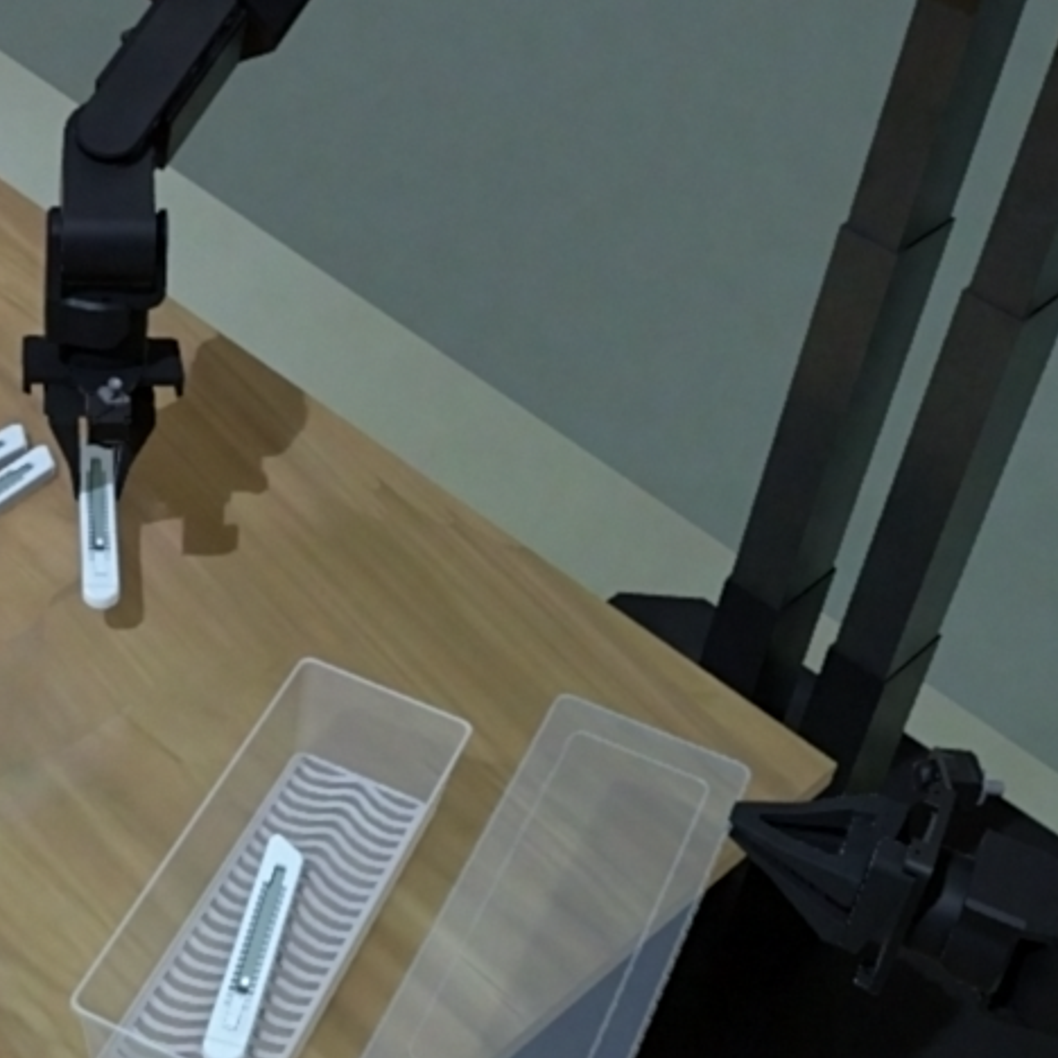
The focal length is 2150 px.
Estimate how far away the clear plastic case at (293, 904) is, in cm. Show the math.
Physical size ≈ 11.4 cm
Edges: (178, 840), (361, 942)
Size in the image = √((361 - 178)² + (942 - 840)²) = 210 px
Depth = focal length · physical size / size in the image = 2150 · 11.4 / 210 = 116.7 cm
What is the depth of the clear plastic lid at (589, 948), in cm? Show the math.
Physical size ≈ 11.3 cm
Edges: (453, 886), (664, 983)
Size in the image = √((664 - 453)² + (983 - 886)²) = 232 px
Depth = focal length · physical size / size in the image = 2150 · 11.3 / 232 = 104.7 cm
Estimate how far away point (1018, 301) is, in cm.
137.6
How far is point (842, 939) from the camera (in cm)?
110.8
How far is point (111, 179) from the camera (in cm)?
132.9
